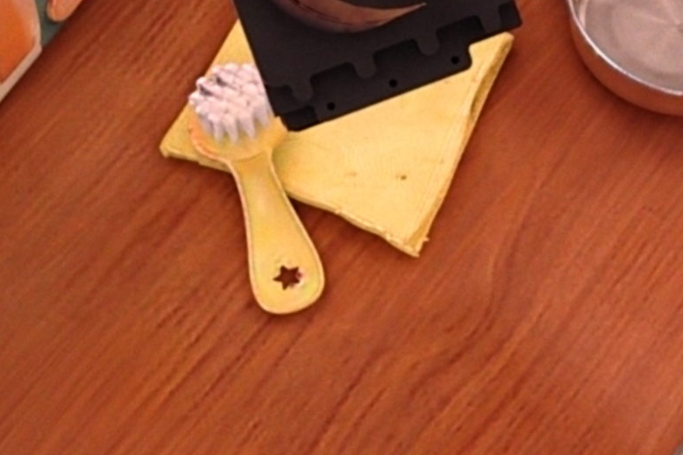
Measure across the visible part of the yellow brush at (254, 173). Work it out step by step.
Real span ≈ 9.7 cm
Edges: (212, 71), (308, 305)
Span in the image = √((308 - 212)² + (305 - 71)²) = 253 px
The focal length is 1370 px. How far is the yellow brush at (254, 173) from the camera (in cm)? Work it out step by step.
Distance from the camera = focal length · real span / span in the image = 1370 · 9.7 / 253 = 52.5 cm
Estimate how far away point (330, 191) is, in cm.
52.8
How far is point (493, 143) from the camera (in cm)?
54.1
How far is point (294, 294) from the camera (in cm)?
51.6
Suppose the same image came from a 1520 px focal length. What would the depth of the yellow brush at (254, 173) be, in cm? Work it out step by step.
Distance from the camera = focal length · real span / span in the image = 1520 · 9.7 / 253 = 58.3 cm
